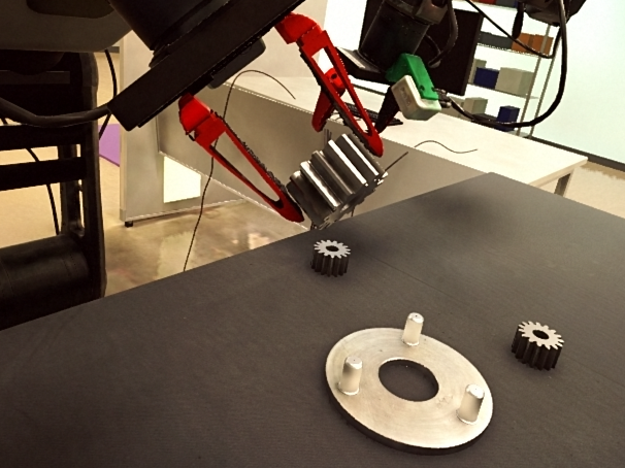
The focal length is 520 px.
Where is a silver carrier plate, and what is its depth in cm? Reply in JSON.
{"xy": [451, 431], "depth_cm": 38.0}
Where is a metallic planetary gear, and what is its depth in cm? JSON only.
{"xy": [324, 202], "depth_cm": 23.6}
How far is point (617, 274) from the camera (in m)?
0.720
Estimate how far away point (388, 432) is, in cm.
36.8
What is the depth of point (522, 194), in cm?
100.4
